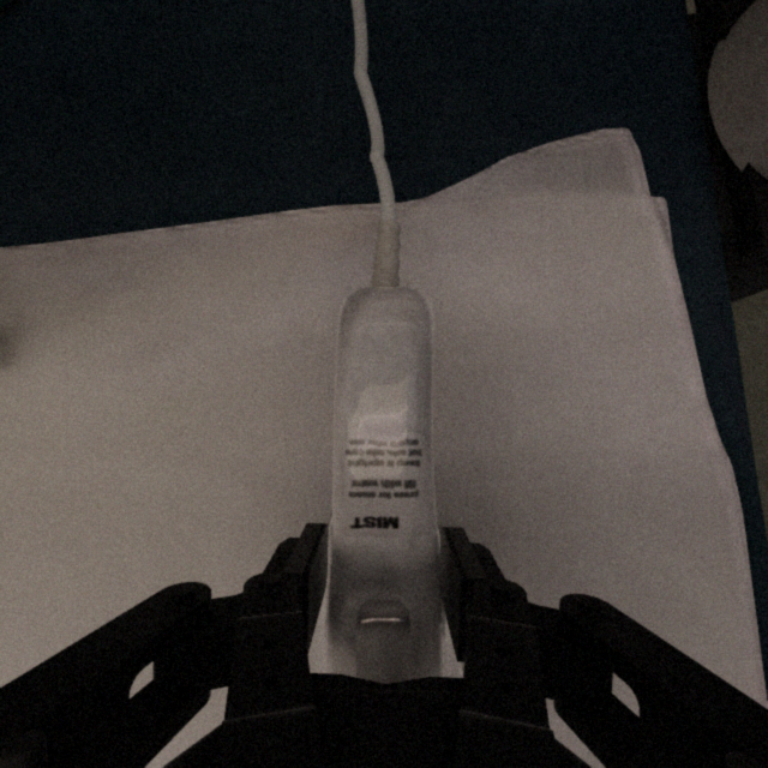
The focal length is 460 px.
Input: Left/right offset of the white power cord located at <361, 45> with respect to the end effector?
Output: Left: 1.0 cm
Input: tcp to the white power cord located at <361, 45> along the approach axis, how far
Output: 7.7 cm
